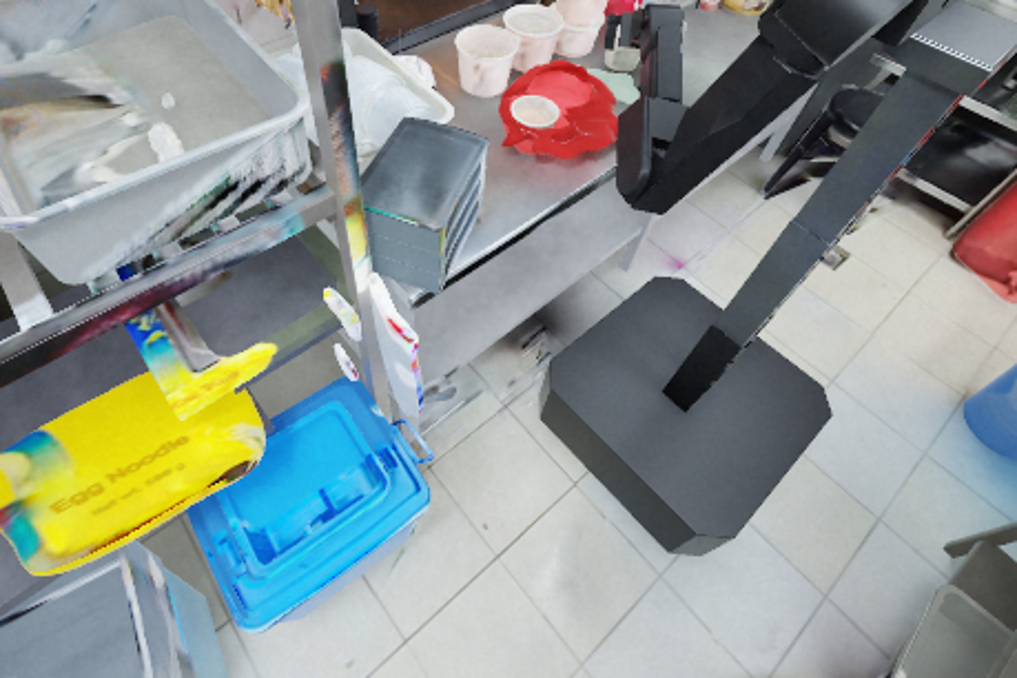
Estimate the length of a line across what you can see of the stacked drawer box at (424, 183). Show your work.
Actual size ≈ 27.9 cm
Opposite edges: (392, 278), (444, 124)
Size in the image = √((444 - 392)² + (278 - 124)²) = 163 px
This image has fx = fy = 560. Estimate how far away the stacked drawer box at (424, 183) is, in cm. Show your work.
Distance = focal length · actual size / size in the image = 560 · 27.9 / 163 = 95.9 cm
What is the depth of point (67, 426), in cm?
94.0
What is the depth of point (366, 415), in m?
1.237
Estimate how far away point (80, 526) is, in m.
0.844
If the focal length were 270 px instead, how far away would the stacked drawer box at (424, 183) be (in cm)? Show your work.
Distance = focal length · actual size / size in the image = 270 · 27.9 / 163 = 46.2 cm
